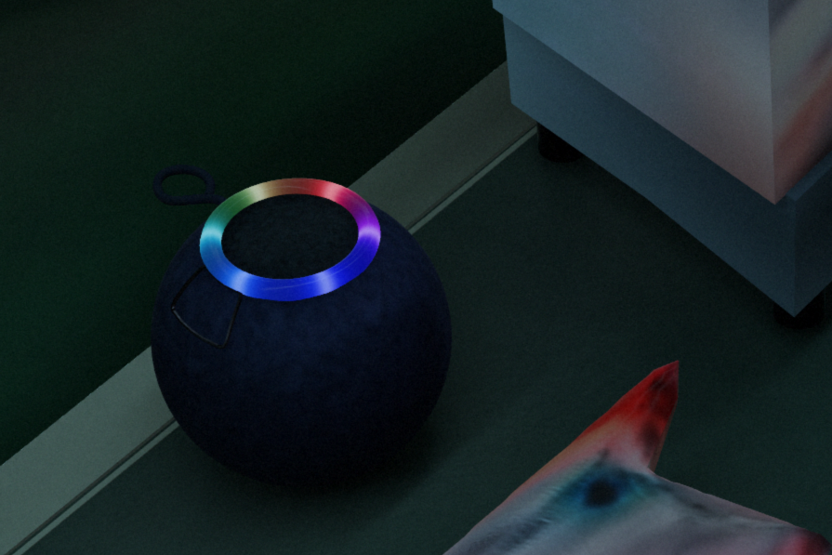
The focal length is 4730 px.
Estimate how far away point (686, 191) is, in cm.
213.3
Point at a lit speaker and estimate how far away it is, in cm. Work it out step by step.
Location: (340, 381)
Edges: (299, 487), (303, 178)
Size in pixels = sqrt((303 - 299)^2 + (487 - 178)^2) = 309 px
Actual size ≈ 13.3 cm
Depth = focal length * actual size / size in pixels = 4730 * 13.3 / 309 = 203.6 cm
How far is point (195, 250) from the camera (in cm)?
203.0
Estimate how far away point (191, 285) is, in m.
2.019
